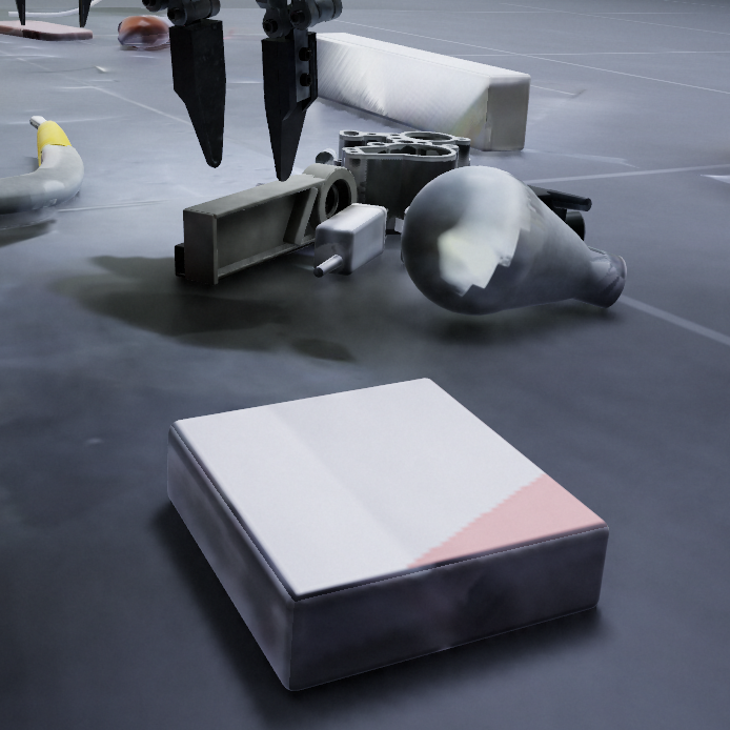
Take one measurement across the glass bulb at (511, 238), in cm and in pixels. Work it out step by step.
Real size: about 5.1 cm
Edge pixels: (508, 172), (516, 308)
Size in pixels = sqrt((516 - 508)^2 + (308 - 172)^2) = 136 px
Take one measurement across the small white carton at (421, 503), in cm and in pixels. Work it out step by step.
Real size: about 8.1 cm
Edge pixels: (209, 563), (542, 470)
Size in pixels = sqrt((542 - 209)^2 + (563 - 470)^2) = 346 px
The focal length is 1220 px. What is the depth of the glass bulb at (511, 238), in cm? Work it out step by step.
Depth = focal length * real size / size in pixels = 1220 * 5.1 / 136 = 45.8 cm
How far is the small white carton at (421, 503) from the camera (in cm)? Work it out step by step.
Depth = focal length * real size / size in pixels = 1220 * 8.1 / 346 = 28.6 cm
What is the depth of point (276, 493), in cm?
27.0
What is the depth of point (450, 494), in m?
0.274
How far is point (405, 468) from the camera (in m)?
0.286
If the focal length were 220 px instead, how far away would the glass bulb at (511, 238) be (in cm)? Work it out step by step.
Depth = focal length * real size / size in pixels = 220 * 5.1 / 136 = 8.2 cm
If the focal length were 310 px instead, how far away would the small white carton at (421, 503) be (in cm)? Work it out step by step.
Depth = focal length * real size / size in pixels = 310 * 8.1 / 346 = 7.3 cm
